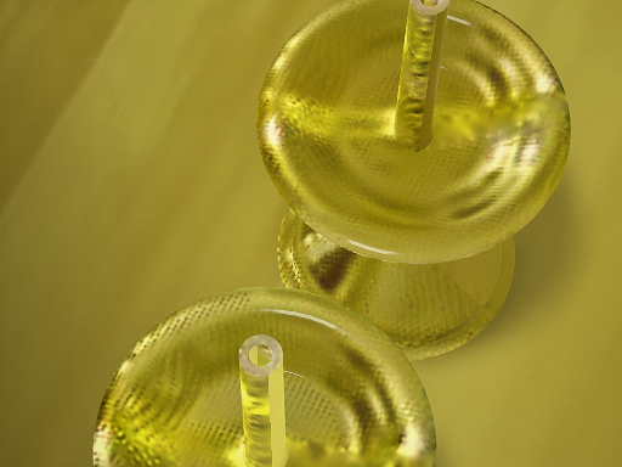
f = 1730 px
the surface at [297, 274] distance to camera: 18.3in
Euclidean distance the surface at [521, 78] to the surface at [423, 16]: 2.4in
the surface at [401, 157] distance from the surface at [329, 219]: 1.1in
